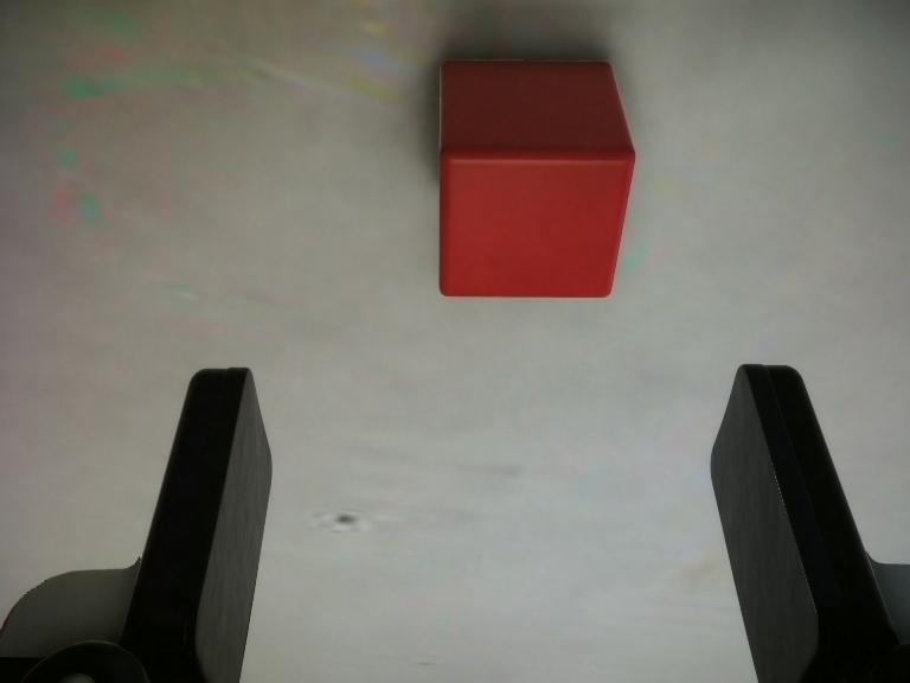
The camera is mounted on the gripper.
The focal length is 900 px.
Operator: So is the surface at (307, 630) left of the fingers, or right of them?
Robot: left
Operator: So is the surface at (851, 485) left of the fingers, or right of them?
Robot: right
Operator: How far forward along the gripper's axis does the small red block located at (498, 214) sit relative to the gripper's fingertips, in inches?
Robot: 1.2 in
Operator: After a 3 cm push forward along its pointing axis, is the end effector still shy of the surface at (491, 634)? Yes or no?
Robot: yes
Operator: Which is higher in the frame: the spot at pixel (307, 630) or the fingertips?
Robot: the fingertips
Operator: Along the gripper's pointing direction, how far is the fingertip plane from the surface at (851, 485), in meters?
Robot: 0.061 m
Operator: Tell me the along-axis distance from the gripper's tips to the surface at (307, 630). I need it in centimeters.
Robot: 6.0 cm
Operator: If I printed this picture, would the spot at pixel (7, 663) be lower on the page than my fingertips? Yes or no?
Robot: yes
